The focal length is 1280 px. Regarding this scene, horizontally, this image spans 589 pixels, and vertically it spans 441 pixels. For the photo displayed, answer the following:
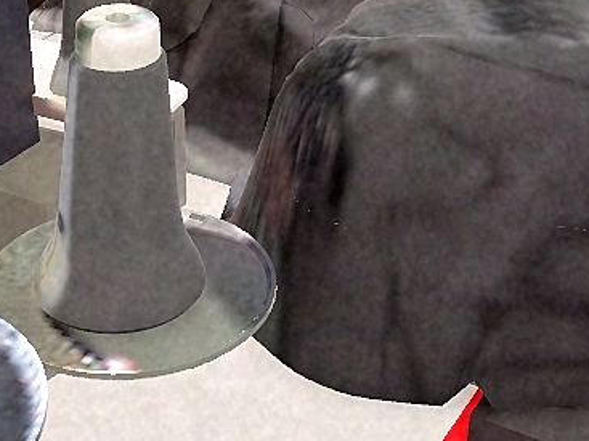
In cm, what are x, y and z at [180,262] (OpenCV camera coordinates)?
(-4.3, 1.6, 48.3)

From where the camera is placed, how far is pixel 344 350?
701 mm

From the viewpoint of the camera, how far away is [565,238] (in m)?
0.677

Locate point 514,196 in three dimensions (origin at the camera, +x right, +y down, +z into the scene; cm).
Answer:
(11.5, -1.3, 67.2)

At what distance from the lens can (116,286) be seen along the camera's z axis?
470 millimetres

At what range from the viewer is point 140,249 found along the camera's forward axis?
46.8 centimetres

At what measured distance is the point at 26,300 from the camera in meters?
0.494

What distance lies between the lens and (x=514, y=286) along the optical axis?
2.246ft

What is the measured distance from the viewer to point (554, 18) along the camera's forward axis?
0.706 meters

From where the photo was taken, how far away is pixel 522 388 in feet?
2.315

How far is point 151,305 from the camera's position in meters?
0.474

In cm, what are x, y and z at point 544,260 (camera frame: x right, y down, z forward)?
(13.2, 2.1, 68.1)
